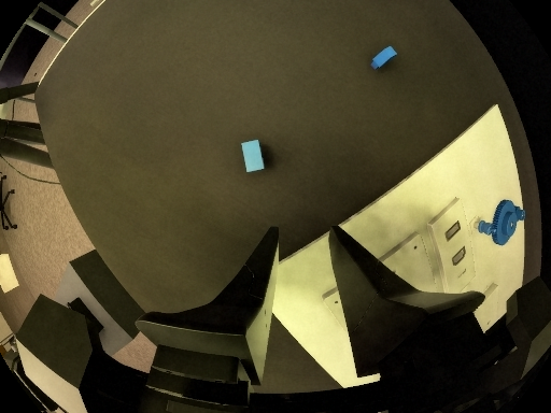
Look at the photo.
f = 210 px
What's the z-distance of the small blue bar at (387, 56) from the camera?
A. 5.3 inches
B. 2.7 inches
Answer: A.
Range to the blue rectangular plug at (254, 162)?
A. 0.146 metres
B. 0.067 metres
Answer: A.
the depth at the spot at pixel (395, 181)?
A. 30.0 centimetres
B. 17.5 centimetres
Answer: B.
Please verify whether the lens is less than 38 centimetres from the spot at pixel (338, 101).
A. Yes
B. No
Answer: A.
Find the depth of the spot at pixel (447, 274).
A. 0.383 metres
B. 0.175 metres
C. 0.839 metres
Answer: B.
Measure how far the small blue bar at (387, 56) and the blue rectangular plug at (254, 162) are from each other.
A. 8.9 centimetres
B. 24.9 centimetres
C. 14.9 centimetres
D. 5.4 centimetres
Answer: C.
